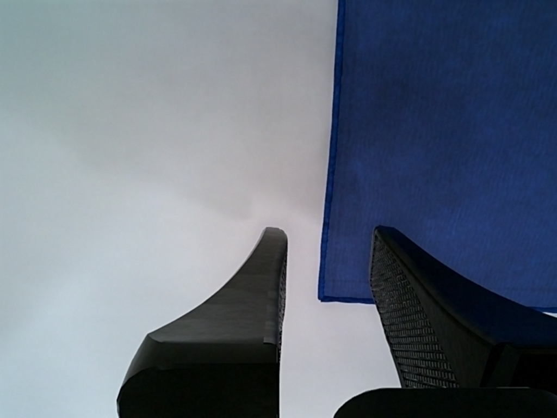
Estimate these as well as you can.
<question>Looking at this photo, would you say the spot at (163, 190) is nearer to the camera than the spot at (188, 8)? Reply YES or NO.</question>
<answer>NO</answer>
<question>What distance separates the spot at (131, 202) from the camera? In centimeters, please. Leave out the unit.</question>
<answer>15.7</answer>
<question>How far back from the lens is the spot at (220, 73)? In centimeters, please. Leave out the unit.</question>
<answer>13.0</answer>
<question>Compute the norm of the vector from the spot at (192, 158) to the spot at (188, 8). In centimeters, please. Leave out the unit.</question>
<answer>4.7</answer>
<question>Give the depth of the spot at (49, 34) relative to the camera. In centimeters, please. Leave out the unit.</question>
<answer>13.3</answer>
<question>Compute the depth of the spot at (192, 158) in camera coordinates. In centimeters, please. Leave out the unit.</question>
<answer>14.5</answer>
<question>Could you check if the spot at (39, 98) is closer to the camera than 9 cm? Reply YES or NO.</question>
<answer>NO</answer>
